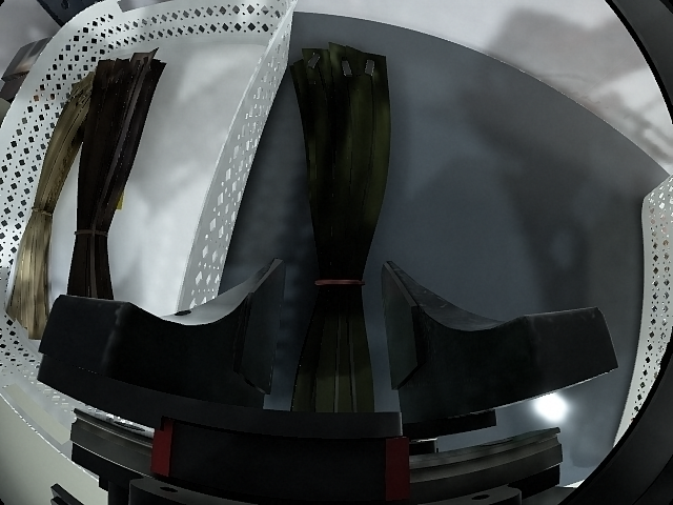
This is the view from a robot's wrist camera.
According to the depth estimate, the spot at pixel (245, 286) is 10 centimeters from the camera.
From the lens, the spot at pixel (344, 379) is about 14 centimeters away.
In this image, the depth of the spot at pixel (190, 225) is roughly 16 centimeters.
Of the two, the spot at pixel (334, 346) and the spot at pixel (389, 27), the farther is the spot at pixel (389, 27).
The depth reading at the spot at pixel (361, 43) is 19 centimeters.
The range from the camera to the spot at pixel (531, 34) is 15 centimeters.
